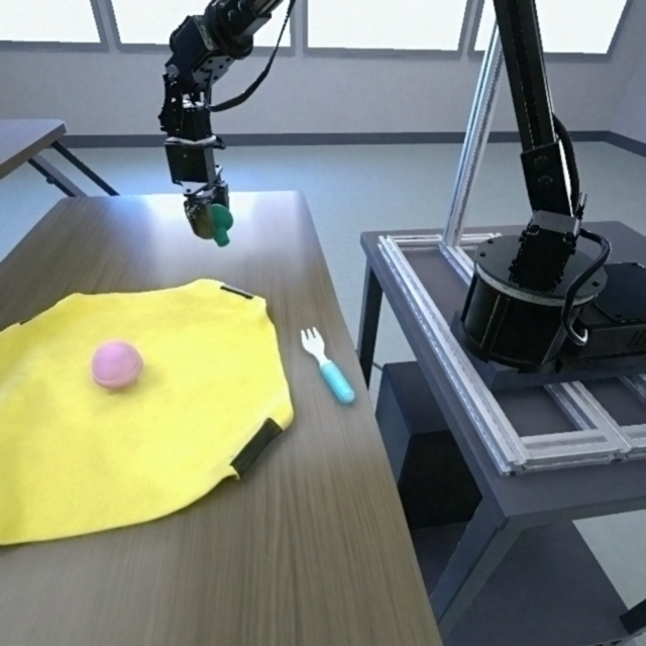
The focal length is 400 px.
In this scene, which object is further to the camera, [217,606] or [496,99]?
[496,99]

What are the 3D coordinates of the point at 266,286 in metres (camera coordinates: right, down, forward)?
(-0.072, -0.047, 0.520)

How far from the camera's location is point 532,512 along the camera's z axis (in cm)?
29.4

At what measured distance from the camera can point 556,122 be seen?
275mm

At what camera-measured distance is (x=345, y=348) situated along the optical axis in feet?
1.409

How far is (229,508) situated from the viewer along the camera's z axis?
291mm

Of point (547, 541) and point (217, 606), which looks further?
point (547, 541)

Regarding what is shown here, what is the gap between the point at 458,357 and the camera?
397 millimetres

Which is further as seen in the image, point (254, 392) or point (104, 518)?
point (254, 392)

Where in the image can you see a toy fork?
(312, 343)

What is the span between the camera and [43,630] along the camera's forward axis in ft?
0.761

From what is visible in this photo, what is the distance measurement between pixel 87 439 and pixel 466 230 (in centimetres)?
60.0

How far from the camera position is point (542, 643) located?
70.0cm

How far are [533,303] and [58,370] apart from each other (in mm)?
426

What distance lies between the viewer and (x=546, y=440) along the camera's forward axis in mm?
317

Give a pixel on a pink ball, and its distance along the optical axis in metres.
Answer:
(110, 363), 0.353 metres

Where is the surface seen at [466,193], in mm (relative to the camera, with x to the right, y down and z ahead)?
(191, -172, 537)

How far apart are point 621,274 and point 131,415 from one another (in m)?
0.470

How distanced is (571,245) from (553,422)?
17.0 cm
